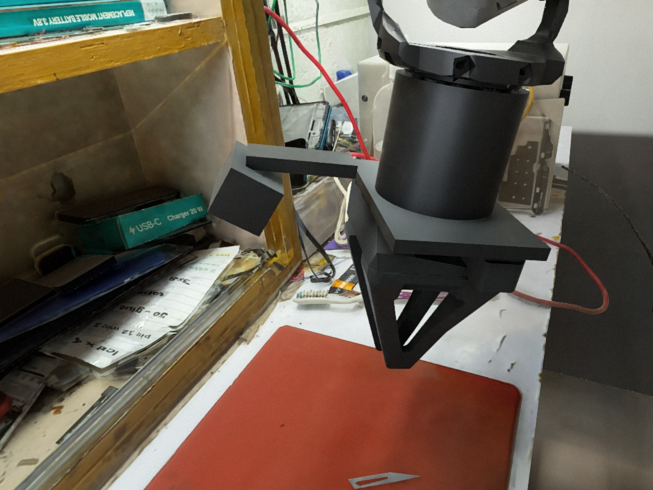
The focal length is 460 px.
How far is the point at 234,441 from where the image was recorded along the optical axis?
0.306 metres

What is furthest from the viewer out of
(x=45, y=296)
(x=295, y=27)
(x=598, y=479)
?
(x=598, y=479)

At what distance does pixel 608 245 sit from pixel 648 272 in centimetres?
10.0

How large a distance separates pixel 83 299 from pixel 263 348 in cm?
14.5

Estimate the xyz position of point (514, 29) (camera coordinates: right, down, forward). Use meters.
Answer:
(0.367, -0.422, 0.901)

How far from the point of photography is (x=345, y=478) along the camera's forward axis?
277 millimetres

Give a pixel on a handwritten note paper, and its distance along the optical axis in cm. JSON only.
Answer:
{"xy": [99, 335], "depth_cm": 36.4}

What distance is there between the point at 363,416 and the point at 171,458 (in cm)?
12.8

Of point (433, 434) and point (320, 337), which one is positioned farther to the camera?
point (320, 337)

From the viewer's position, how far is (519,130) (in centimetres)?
52.0

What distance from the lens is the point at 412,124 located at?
18.9 cm

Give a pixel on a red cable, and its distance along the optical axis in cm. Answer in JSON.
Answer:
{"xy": [596, 279], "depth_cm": 46.0}

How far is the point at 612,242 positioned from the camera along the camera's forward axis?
101.1 centimetres

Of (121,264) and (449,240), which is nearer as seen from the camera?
(449,240)

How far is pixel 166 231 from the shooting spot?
43.9cm

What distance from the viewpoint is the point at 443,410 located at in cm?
31.3

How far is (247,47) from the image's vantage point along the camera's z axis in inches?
14.24

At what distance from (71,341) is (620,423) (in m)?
1.200

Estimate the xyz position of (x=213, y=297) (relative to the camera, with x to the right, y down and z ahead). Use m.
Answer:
(-0.100, 0.047, 0.409)

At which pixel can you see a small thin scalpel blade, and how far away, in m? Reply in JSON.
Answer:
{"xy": [395, 478], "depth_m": 0.271}

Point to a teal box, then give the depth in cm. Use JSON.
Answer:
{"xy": [152, 222], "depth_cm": 42.9}
